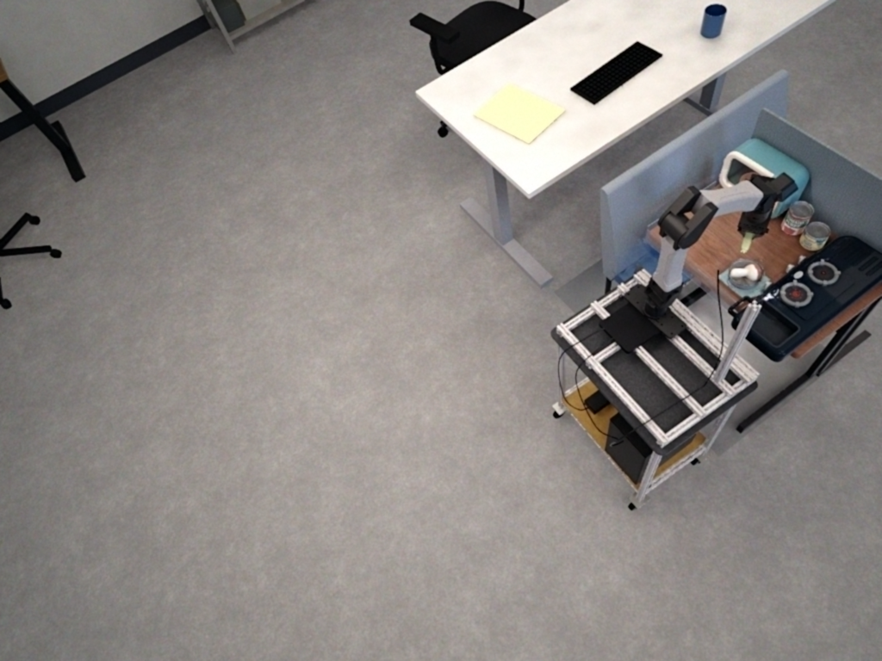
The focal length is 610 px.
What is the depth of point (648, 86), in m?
2.28
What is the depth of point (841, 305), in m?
1.70
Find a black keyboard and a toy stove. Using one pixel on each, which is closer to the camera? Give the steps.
Black keyboard: pixel (624, 59), depth ≈ 234.4 cm
Toy stove: pixel (775, 327), depth ≈ 173.1 cm
Comparison: 173.1 < 234.4
Closer: toy stove
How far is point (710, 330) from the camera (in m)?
1.77
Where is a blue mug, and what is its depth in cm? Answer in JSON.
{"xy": [711, 21], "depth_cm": 228.6}
